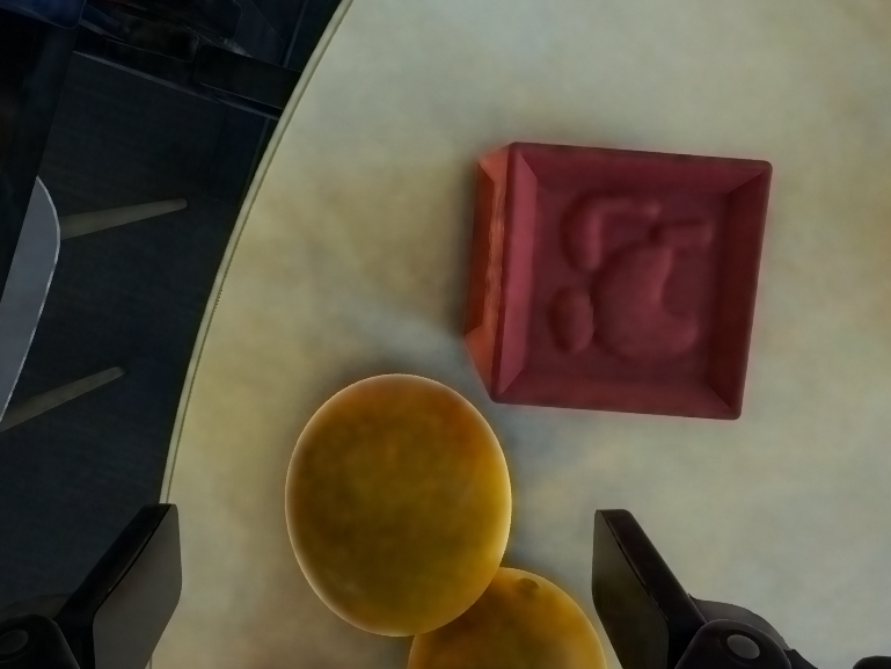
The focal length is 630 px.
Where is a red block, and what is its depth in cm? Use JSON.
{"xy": [634, 242], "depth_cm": 13.3}
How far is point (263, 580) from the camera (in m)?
0.198
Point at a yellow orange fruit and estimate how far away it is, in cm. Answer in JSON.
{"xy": [353, 481], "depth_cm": 13.9}
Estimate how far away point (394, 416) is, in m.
0.148
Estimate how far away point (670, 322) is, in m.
0.133
